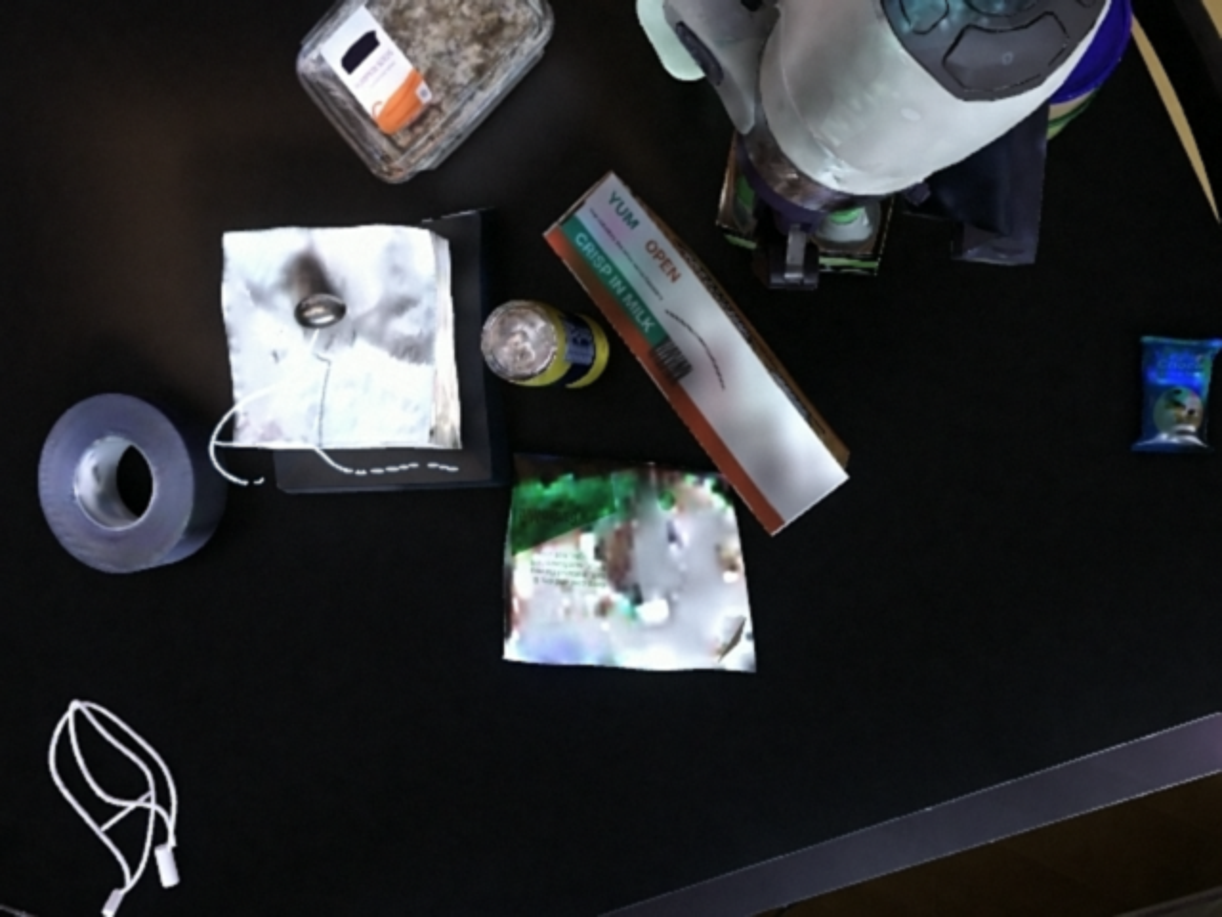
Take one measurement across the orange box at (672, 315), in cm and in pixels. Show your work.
True size ≈ 19.3 cm
Edges: (581, 198), (817, 502)
Size in pixels = sqrt((817 - 581)^2 + (502 - 198)^2) = 385 px
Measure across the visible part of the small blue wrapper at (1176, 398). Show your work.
True size ≈ 7.9 cm
Edges: (1172, 452), (1181, 340)
Size in pixels = sqrt((1181 - 1172)^2 + (452 - 340)^2) = 112 px
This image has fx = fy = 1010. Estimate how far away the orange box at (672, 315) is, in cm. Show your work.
Distance from the camera = focal length * true size / size in pixels = 1010 * 19.3 / 385 = 50.6 cm
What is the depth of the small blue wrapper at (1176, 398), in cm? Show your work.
Distance from the camera = focal length * true size / size in pixels = 1010 * 7.9 / 112 = 71.2 cm
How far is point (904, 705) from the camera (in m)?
0.771
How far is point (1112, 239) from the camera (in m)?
0.723
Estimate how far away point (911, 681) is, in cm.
76.9
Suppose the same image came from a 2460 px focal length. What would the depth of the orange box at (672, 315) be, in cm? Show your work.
Distance from the camera = focal length * true size / size in pixels = 2460 * 19.3 / 385 = 123.3 cm
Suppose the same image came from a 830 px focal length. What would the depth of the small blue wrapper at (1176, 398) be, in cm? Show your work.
Distance from the camera = focal length * true size / size in pixels = 830 * 7.9 / 112 = 58.5 cm
